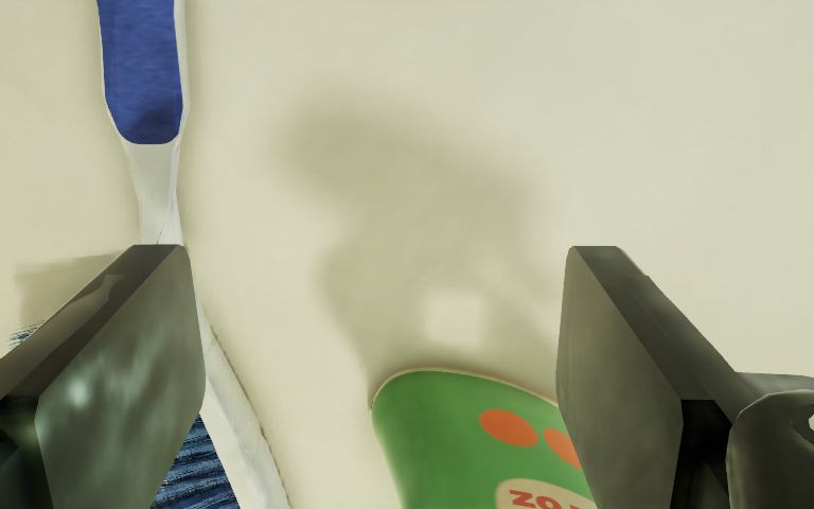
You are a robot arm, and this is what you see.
Question: For this frame, decide whether the end effector is aligned with the blue brush at (126, 34) to within 4 centimetres.
Answer: no

Question: For this frame, decide whether the end effector is aligned with point (541, 98) to within 4 centimetres.
Answer: no

Question: For alignment with point (17, 95), how should the TCP move sideways and vertically in the tool frame?
Answer: 12.7 centimetres to the left / 0.6 centimetres up

